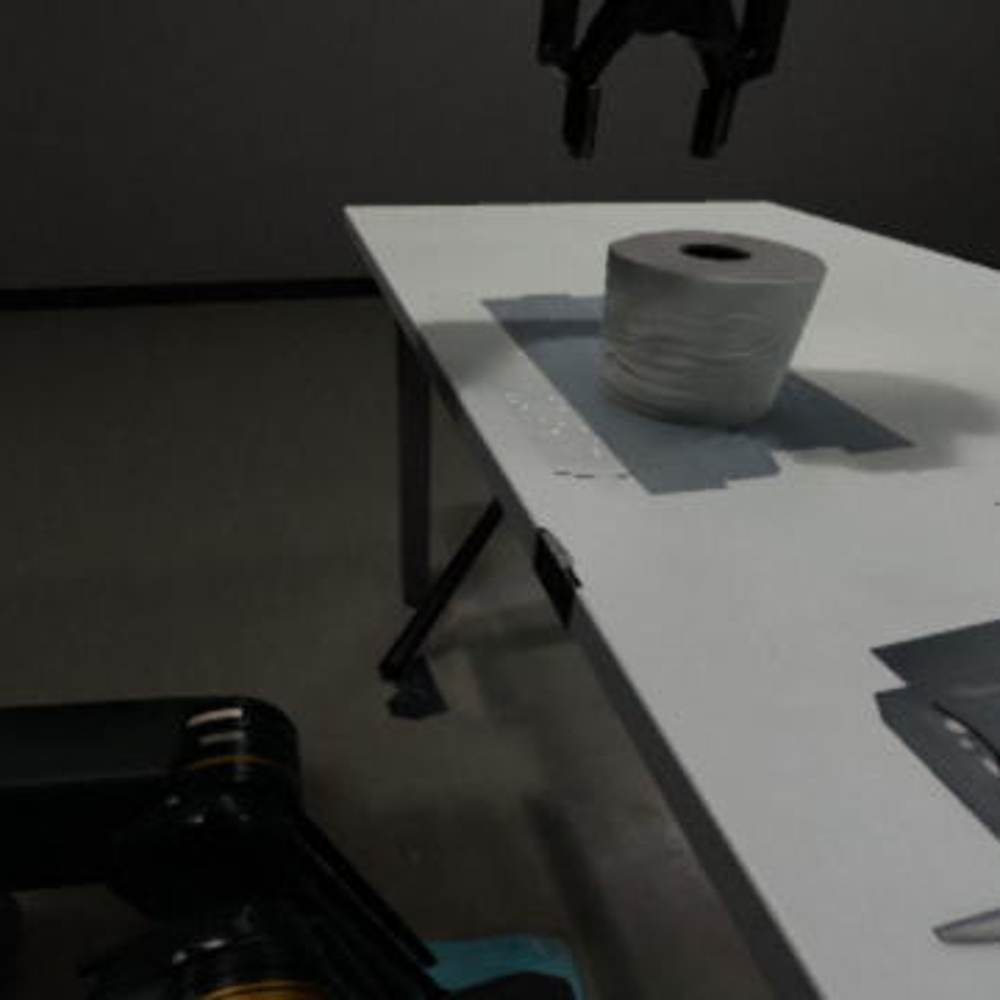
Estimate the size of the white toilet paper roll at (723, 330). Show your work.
True span ≈ 12.5 cm
Edge pixels: (603, 318), (799, 339)
Span in pixels = √((799 - 603)² + (339 - 318)²) = 197 px
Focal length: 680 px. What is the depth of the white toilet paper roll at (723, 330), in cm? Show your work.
Depth = focal length × true span / span in pixels = 680 × 12.5 / 197 = 43.1 cm
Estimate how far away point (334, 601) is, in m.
1.395
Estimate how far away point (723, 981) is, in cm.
83.9
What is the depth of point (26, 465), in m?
1.798
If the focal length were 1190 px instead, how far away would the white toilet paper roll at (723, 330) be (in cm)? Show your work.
Depth = focal length × true span / span in pixels = 1190 × 12.5 / 197 = 75.5 cm
